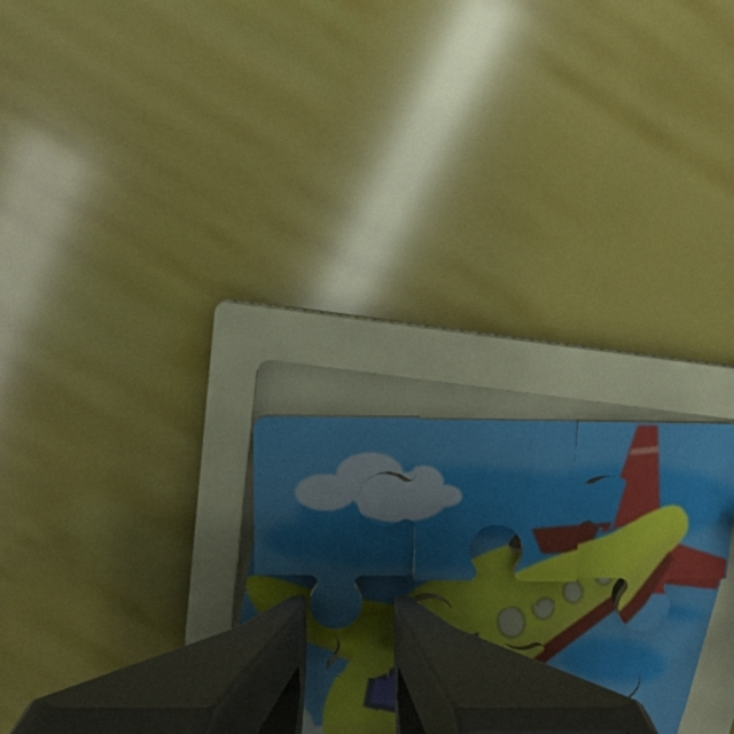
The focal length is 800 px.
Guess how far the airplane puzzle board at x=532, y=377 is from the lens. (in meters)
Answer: 0.141 meters
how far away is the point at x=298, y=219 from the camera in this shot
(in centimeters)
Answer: 13.9 centimeters
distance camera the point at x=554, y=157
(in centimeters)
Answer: 13.7 centimeters
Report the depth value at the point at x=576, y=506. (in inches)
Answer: 5.7 inches
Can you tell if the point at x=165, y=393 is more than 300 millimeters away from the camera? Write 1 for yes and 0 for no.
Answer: 0
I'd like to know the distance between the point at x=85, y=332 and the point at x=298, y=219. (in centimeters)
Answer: 4.4 centimeters
